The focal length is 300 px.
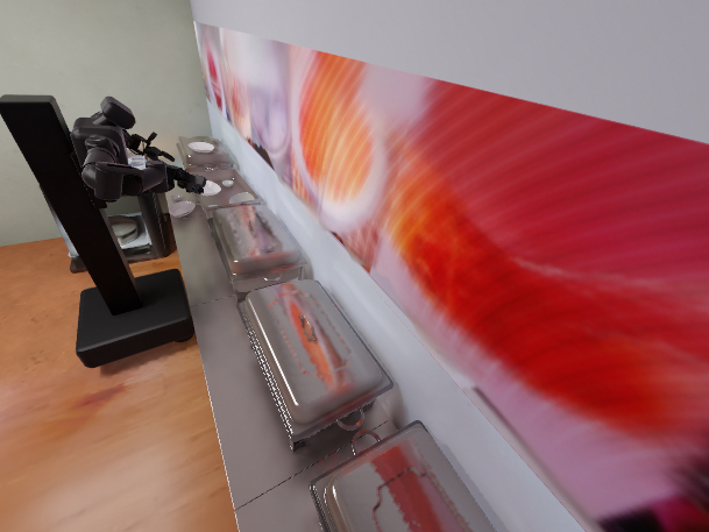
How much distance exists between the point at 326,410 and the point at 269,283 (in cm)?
65.4

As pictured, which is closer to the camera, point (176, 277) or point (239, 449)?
point (239, 449)

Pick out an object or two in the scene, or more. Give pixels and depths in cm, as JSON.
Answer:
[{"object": "steel chafing dish", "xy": [270, 275], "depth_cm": 126.2}]

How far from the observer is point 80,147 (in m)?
1.241

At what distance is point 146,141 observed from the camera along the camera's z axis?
1.829 meters

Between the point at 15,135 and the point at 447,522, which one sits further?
the point at 15,135

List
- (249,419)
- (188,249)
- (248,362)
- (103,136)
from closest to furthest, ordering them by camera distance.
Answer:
(249,419)
(248,362)
(103,136)
(188,249)

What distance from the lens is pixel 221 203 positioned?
69.84 inches

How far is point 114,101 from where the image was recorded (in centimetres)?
127.9

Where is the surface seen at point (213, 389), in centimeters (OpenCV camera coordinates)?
(-49.0, 42.6, 102.4)

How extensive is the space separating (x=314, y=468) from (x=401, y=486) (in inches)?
13.28

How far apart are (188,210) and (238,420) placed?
1472mm

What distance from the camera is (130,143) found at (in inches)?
71.06

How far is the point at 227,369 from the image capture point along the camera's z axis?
1.087 m

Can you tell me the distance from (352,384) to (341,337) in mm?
168

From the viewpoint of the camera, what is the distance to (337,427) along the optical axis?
3.204 feet

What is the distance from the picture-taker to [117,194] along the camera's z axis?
1.053 m

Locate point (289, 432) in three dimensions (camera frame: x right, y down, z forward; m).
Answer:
(-0.168, 0.425, 0.762)
